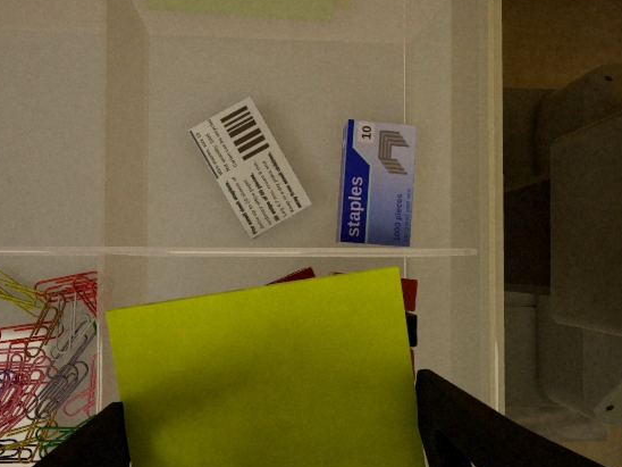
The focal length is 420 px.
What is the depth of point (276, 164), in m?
0.171
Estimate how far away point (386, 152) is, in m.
0.174
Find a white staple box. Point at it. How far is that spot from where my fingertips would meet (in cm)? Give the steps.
Where the fingertips would meet: at (273, 403), depth ≈ 11.2 cm
White staple box: at (227, 134), depth ≈ 17.0 cm
Ahead = object depth - fingertip depth = 17.0 - 11.2 = 5.8 cm
Right of the fingertips ≈ -2.1 cm
Down from the fingertips ≈ -8.7 cm
Straight-line distance = √(ahead² + right² + down²) = √(5.8² + (-2.1)² + (-8.7)²) = 10.7 cm
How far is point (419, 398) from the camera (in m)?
0.110
